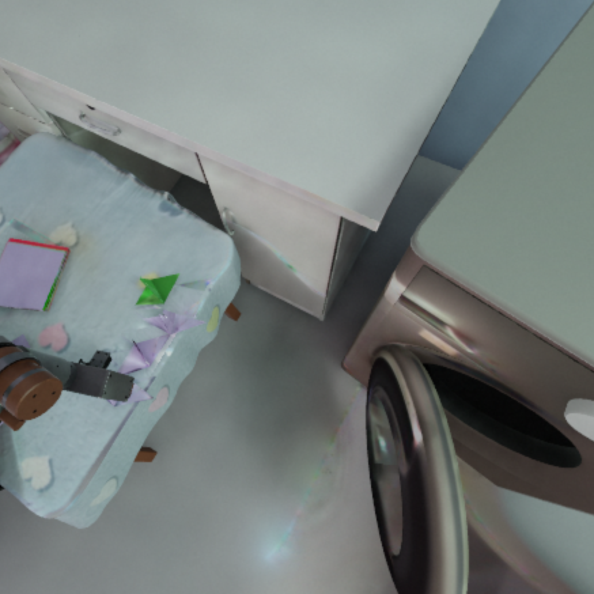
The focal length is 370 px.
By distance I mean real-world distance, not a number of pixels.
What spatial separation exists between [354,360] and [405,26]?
728 millimetres

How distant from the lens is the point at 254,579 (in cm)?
100.8

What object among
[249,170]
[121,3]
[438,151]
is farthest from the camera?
[438,151]

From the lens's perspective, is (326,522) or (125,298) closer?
(125,298)

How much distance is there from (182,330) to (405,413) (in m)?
0.465

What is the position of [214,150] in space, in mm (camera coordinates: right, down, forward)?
(-139, -240, 616)

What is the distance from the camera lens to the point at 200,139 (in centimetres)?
62.4

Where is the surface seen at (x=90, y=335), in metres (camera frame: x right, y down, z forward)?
(-0.446, 0.084, 0.760)

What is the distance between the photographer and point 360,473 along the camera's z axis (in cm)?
110.5

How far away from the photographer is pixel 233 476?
1103 millimetres

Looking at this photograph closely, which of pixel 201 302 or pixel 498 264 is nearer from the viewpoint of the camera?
pixel 498 264

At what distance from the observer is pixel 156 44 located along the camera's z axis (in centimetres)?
70.1

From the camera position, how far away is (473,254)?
40.9 cm

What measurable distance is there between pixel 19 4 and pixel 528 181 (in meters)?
0.989

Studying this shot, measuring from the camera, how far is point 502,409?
0.954 metres

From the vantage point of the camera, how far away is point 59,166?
913 mm

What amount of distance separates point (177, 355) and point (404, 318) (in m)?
0.480

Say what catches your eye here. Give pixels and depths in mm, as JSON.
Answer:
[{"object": "washing machine door", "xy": [430, 466], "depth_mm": 506}]
